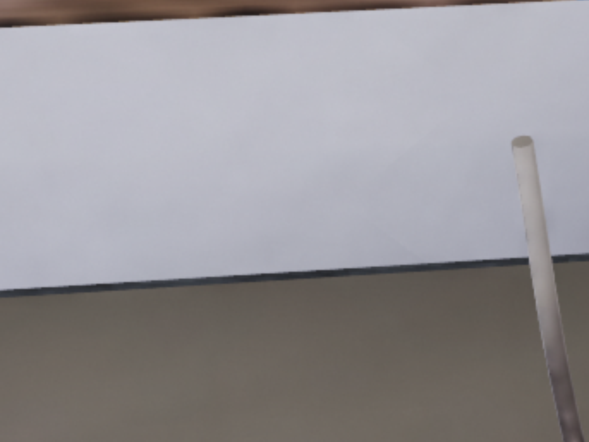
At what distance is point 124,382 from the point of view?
10.015 ft

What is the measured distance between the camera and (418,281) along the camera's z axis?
3190mm

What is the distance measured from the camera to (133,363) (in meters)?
3.08

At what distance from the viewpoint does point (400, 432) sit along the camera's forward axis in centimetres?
299.2

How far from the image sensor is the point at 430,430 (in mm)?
2994

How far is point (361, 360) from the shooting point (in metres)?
3.08
